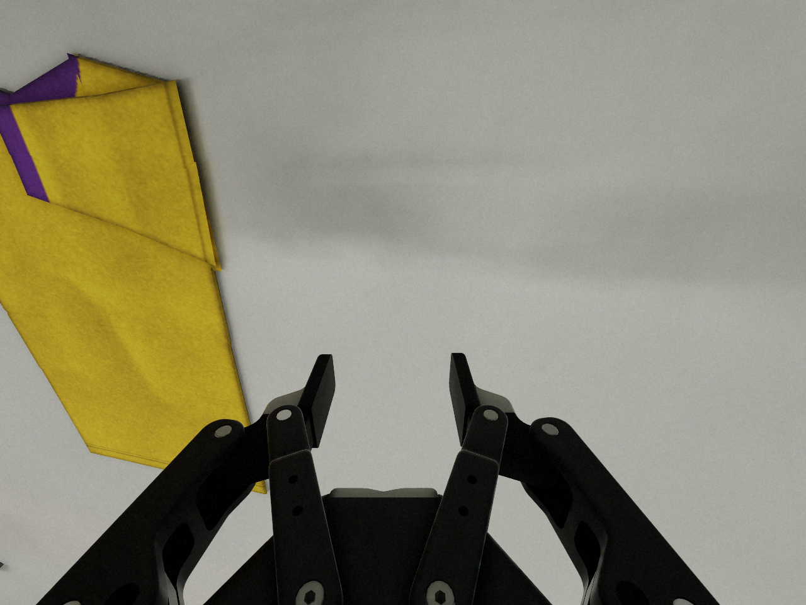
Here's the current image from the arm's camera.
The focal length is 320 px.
Prompt: how far in front of the tool tip is the point at [629, 189], along the approach
Response: 6.0 cm

Prompt: In order to align with the point at [80, 312], should the arm translate left or right?
Response: left

Prompt: Work out how far the gripper fingertips are from the point at [431, 215].
Response: 10.5 cm

